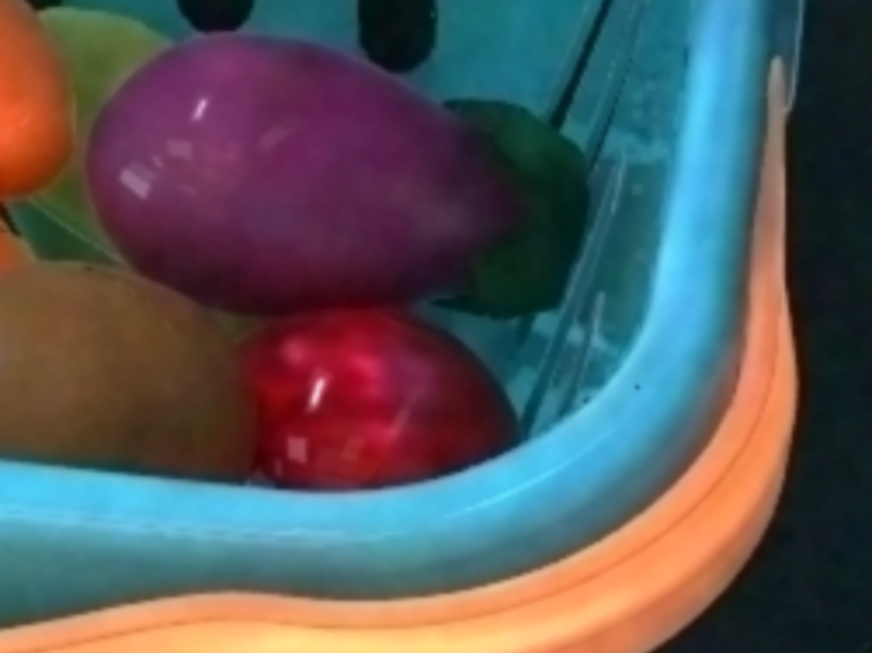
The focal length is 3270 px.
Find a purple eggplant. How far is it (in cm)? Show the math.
Position in the image: (411, 196)
Edges: (318, 308), (354, 55)
Apparent size = sqrt((354 - 318)**2 + (308 - 55)**2) = 256 px
Physical size ~ 3.6 cm
Distance = focal length * physical size / apparent size = 3270 * 3.6 / 256 = 46.0 cm
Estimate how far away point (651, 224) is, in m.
0.374
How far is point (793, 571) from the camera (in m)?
0.502
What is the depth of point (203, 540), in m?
0.326
